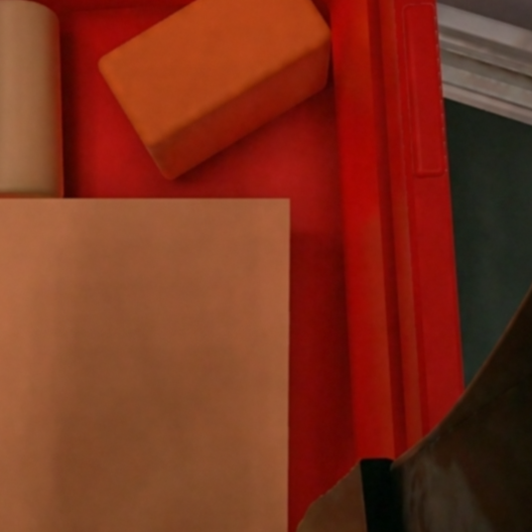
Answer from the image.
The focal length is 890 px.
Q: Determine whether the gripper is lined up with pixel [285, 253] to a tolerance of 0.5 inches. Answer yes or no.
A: no
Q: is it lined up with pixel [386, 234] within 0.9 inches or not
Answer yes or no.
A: no
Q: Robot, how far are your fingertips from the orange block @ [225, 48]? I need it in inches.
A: 3.9
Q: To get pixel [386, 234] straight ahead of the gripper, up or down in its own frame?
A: up
